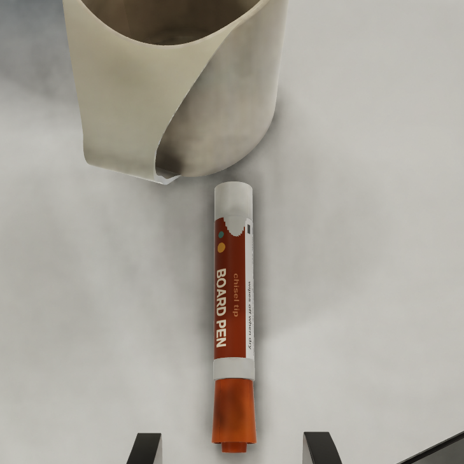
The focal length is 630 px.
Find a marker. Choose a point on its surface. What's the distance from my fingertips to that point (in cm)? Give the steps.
Where the fingertips would meet: at (232, 462), depth: about 18.2 cm
Marker: at (233, 335), depth: about 26.3 cm
Ahead = object depth - fingertip depth = 26.3 - 18.2 = 8.1 cm
Right of the fingertips: about 0.1 cm
Down from the fingertips: about -3.3 cm
Distance = sqrt(ahead^2 + right^2 + down^2) = sqrt(8.1^2 + 0.1^2 + (-3.3)^2) = 8.7 cm
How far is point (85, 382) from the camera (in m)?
0.27
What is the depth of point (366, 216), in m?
0.29
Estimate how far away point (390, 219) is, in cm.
29.1
